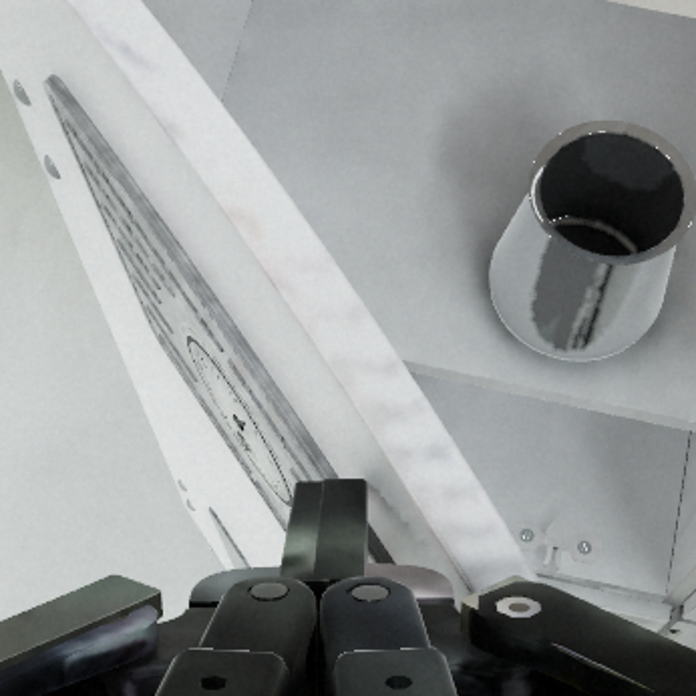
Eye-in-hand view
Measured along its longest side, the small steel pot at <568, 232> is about 3.3 inches.
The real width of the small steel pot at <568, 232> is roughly 2.1 inches.
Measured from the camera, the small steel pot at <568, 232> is 19.6 inches away.
